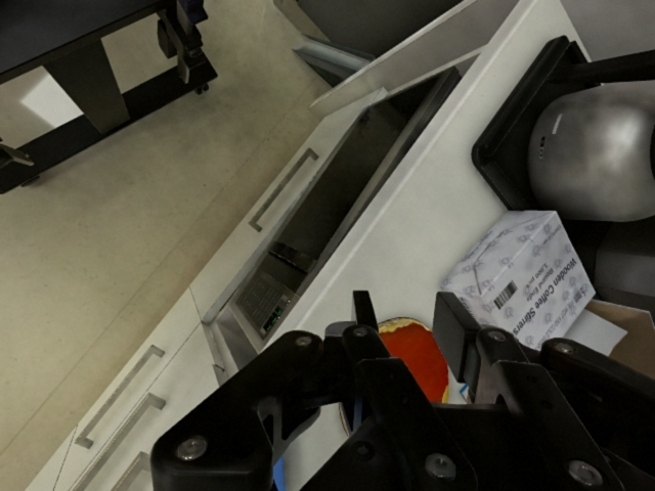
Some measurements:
which nearer the surface at 526,97 or the white drawer at 171,325 = surface at 526,97
d(the white drawer at 171,325, the surface at 116,252) (millimetres) = 319
camera range to the surface at 198,86 (millimetres) = 1005
camera range to the surface at 275,162 (millimetres) = 1227
the surface at 71,406/the surface at 15,174 farther from lens = surface at 71,406
sensor-to-surface at 116,252 distance (millimetres) = 1063
depth of the surface at 22,104 (millimetres) = 942
